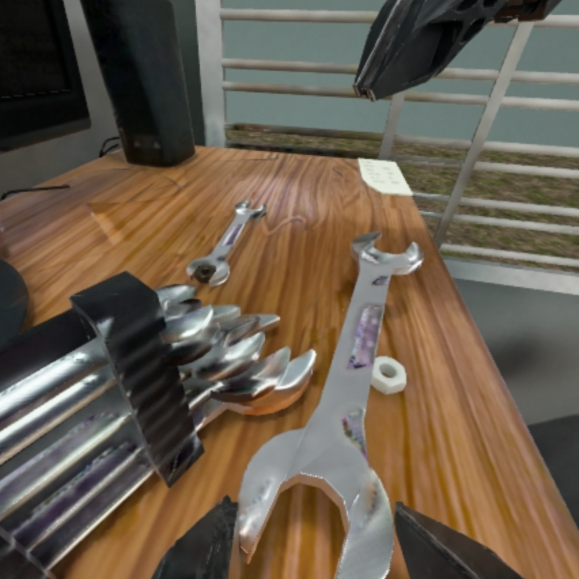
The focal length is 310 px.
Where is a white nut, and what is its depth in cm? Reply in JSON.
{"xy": [397, 371], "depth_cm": 13.9}
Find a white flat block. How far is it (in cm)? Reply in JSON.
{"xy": [375, 178], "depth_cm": 36.9}
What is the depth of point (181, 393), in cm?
10.0
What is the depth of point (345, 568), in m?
0.062
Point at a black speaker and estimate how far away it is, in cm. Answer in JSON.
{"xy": [133, 23], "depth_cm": 29.4}
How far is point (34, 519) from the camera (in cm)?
8.4
